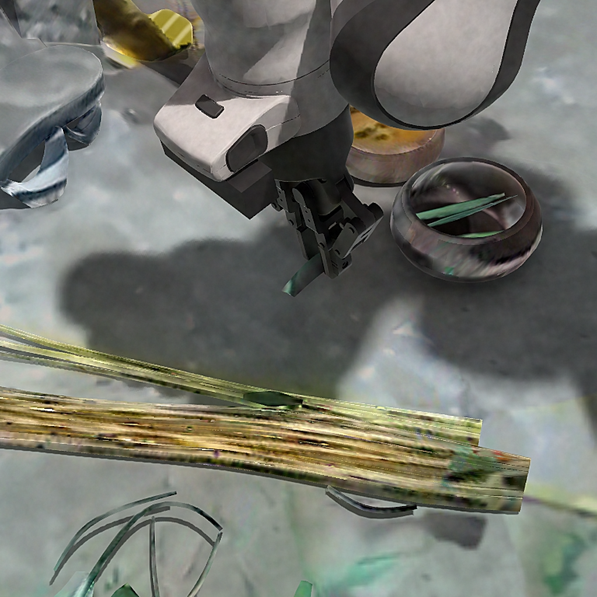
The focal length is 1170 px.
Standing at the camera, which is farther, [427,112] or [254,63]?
[254,63]

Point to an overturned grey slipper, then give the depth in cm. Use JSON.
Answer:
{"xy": [58, 94], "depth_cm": 107.8}

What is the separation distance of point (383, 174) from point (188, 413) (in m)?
0.34

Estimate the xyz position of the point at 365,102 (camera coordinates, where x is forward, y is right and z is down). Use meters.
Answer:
(0.613, 0.035, -0.103)

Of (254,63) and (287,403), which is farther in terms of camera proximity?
(287,403)

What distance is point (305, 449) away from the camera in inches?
33.81

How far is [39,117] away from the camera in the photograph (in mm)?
1052

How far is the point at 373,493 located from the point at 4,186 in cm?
43.4

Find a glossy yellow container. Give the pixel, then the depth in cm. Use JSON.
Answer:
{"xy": [139, 31], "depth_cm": 134.0}

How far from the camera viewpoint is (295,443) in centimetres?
86.3

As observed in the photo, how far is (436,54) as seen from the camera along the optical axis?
581mm

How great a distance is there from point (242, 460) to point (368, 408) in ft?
0.35

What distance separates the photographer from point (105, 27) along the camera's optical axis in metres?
1.36

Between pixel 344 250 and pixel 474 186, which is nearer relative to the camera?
pixel 344 250

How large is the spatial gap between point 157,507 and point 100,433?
87 mm

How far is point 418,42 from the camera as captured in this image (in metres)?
0.58

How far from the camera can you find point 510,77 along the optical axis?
613 millimetres

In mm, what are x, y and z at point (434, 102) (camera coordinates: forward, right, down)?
(600, 70, -101)

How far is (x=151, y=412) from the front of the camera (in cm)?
88.9
